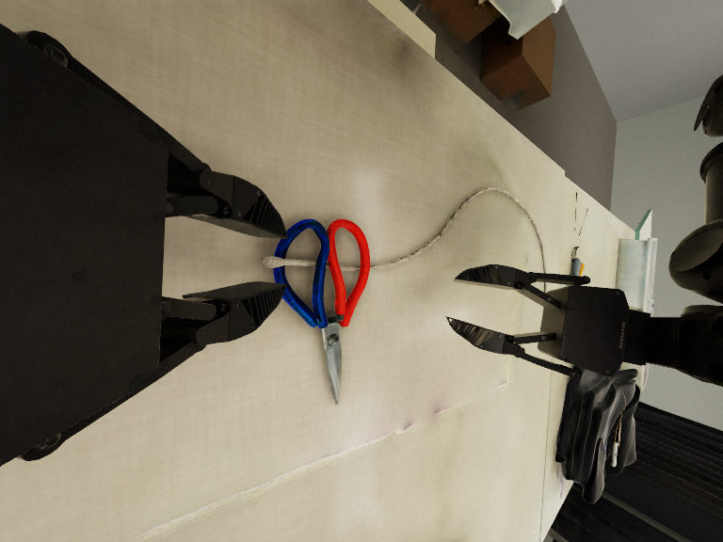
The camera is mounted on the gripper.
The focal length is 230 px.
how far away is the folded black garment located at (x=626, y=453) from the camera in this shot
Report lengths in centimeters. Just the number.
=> 98.8
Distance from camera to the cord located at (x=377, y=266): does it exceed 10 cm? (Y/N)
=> Y.
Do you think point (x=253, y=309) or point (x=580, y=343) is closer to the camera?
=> point (x=253, y=309)
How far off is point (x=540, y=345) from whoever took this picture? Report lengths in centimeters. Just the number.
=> 26.6
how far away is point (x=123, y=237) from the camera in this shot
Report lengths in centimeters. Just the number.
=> 6.0
